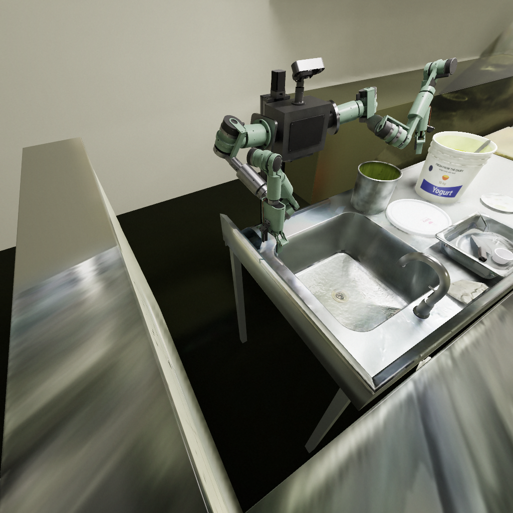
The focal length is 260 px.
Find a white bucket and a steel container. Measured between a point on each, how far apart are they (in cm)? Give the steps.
White bucket: pixel (437, 177), depth: about 125.9 cm
Steel container: pixel (379, 183), depth: about 115.0 cm
Offset in the image plane: about 33.2 cm
Depth offset = 125.9 - 115.0 = 10.9 cm
Distance = sqrt(offset in the image plane^2 + depth offset^2) = sqrt(33.2^2 + 10.9^2) = 34.9 cm
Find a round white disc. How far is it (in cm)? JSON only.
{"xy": [419, 213], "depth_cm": 124.9}
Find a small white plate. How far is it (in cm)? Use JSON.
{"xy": [498, 201], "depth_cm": 133.1}
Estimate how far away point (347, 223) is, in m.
1.333
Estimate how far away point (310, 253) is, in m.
1.336
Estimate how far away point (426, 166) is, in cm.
130.5
